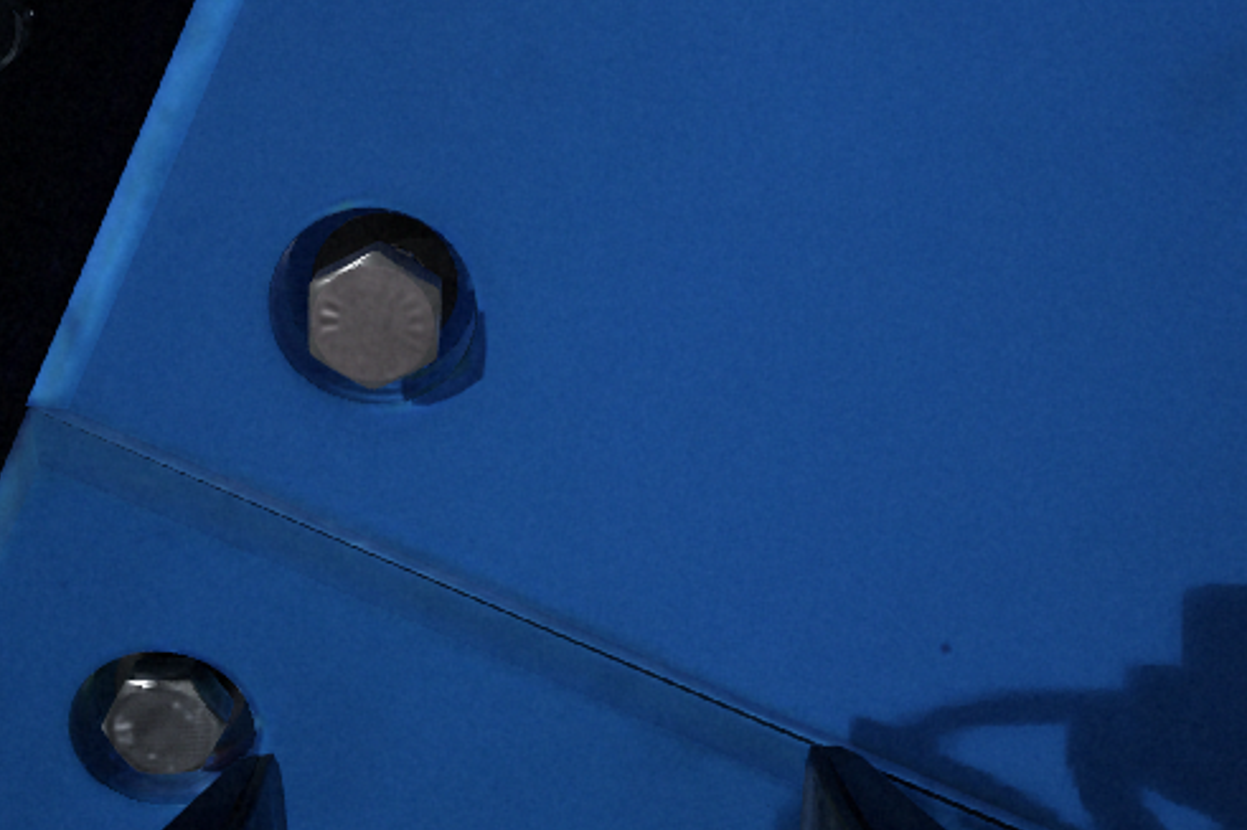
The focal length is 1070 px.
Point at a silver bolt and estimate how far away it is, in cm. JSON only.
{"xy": [392, 326], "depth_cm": 19.6}
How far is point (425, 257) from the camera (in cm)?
21.7
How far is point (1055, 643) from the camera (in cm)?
23.3
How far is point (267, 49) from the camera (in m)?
0.193
